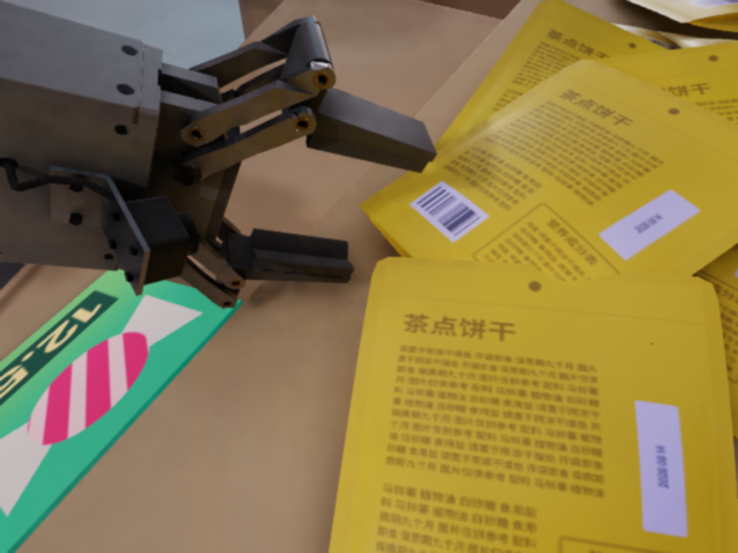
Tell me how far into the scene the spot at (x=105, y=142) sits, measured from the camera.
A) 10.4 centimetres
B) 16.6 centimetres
B
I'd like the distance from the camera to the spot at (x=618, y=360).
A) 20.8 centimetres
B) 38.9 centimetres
A
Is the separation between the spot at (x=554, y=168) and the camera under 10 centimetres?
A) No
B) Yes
A
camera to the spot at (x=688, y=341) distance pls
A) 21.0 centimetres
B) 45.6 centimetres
A
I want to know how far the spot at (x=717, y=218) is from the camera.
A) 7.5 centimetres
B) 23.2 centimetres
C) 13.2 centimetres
B
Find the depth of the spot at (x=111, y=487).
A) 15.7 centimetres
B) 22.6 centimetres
B
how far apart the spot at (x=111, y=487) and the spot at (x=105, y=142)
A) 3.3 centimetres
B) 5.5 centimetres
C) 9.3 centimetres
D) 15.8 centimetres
D
